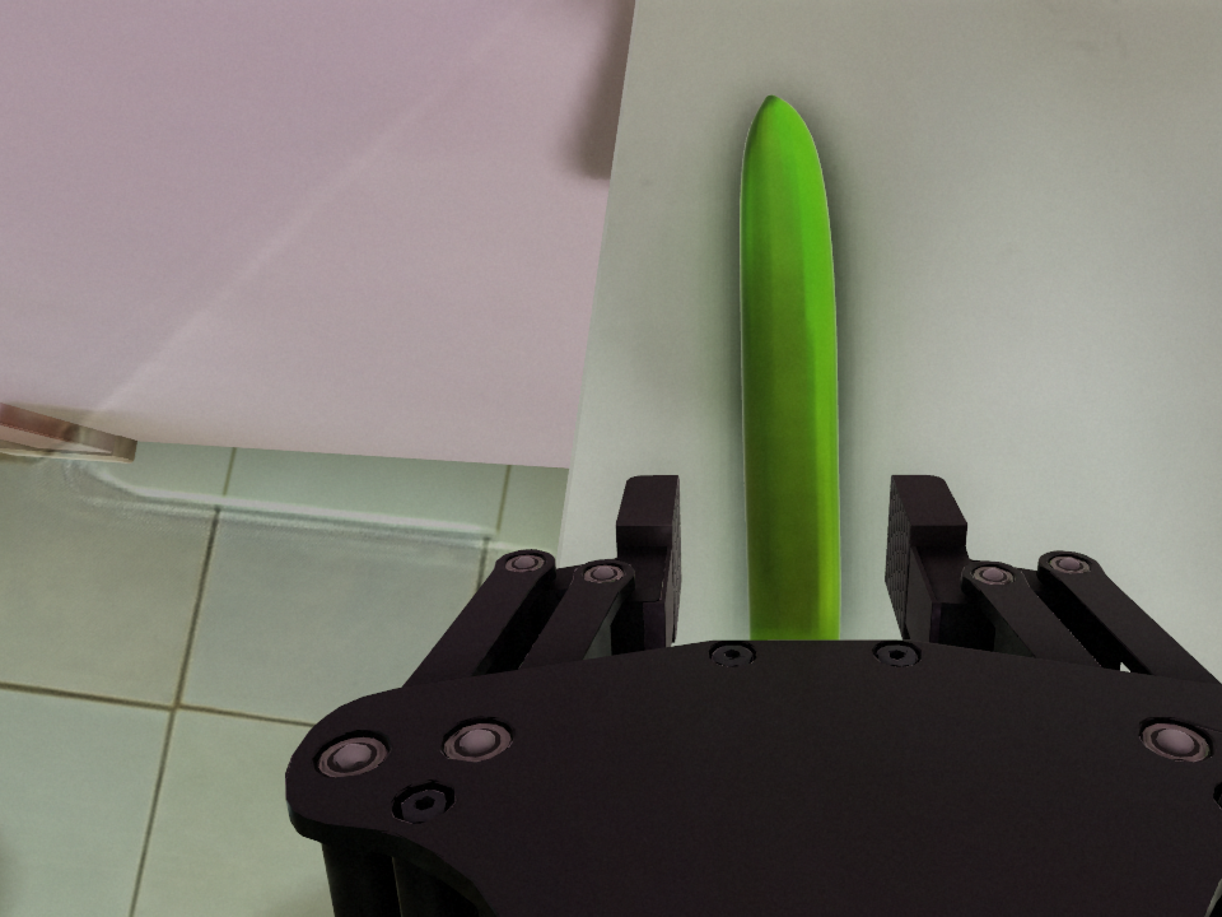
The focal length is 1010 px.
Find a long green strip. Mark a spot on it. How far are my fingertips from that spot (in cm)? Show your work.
Where the fingertips would meet: pixel (784, 540), depth: about 15.2 cm
Long green strip: pixel (805, 376), depth: about 19.3 cm
Ahead = object depth - fingertip depth = 19.3 - 15.2 = 4.1 cm
Right of the fingertips: about 0.6 cm
Down from the fingertips: about -2.8 cm
Total distance = sqrt(ahead^2 + right^2 + down^2) = sqrt(4.1^2 + 0.6^2 + (-2.8)^2) = 5.0 cm
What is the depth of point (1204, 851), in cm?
7.4
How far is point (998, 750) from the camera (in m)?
0.09
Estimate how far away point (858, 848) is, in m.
0.07
